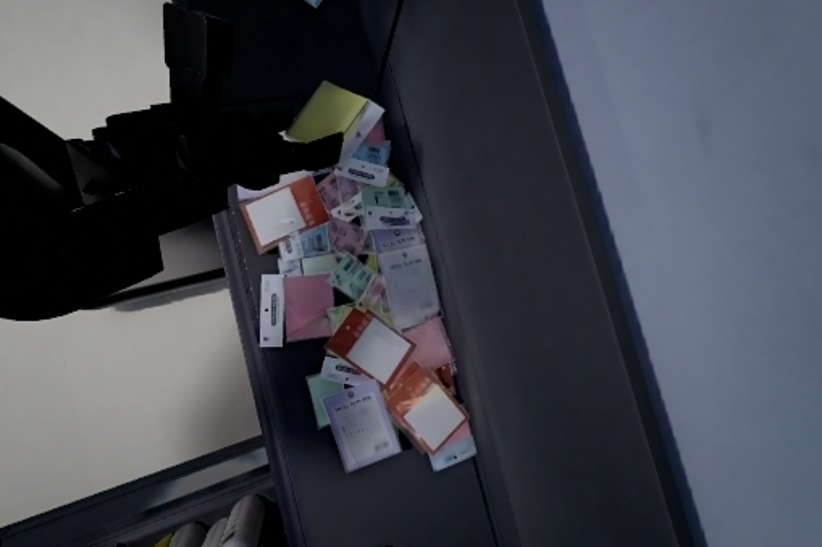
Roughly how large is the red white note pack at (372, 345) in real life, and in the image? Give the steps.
Actual size ≈ 12.7 cm
Edges: (341, 323), (403, 367)
Size in pixels = √((403 - 341)² + (367 - 323)²) = 76 px
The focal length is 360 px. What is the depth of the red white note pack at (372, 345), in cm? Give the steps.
Depth = focal length · actual size / size in pixels = 360 · 12.7 / 76 = 60.2 cm
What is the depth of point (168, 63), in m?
0.30
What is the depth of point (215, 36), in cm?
27.9
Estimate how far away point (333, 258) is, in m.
0.60
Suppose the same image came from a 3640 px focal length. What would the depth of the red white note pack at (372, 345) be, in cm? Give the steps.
Depth = focal length · actual size / size in pixels = 3640 · 12.7 / 76 = 608.3 cm
